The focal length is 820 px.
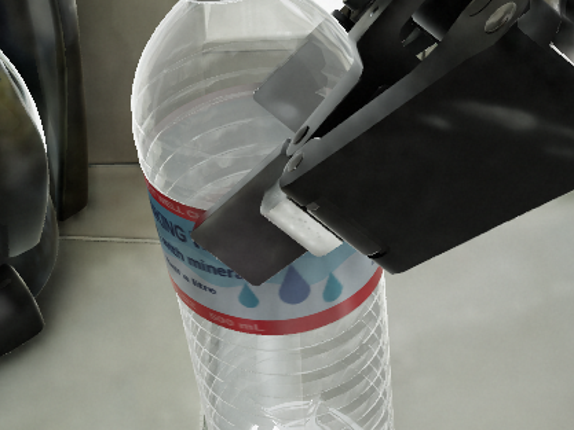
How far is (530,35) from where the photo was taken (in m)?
0.118

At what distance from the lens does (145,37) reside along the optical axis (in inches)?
19.19

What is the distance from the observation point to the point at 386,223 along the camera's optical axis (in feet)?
0.498

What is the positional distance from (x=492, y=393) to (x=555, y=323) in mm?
65

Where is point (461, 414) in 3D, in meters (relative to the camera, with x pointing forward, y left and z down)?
(0.599, -0.110, 0.129)

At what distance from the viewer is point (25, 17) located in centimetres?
45.3

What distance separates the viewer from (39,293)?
1.428 ft

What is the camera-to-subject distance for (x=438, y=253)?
154 millimetres

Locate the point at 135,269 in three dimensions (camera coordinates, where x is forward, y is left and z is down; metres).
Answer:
(0.452, 0.084, 0.031)

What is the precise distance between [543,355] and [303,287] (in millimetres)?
394

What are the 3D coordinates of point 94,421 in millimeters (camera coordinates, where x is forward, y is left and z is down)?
(368, 86, 92)

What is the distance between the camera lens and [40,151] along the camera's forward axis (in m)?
0.329

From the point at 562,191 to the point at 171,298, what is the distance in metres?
0.319

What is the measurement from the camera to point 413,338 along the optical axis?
0.568 meters

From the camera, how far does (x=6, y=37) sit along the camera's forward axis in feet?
1.539
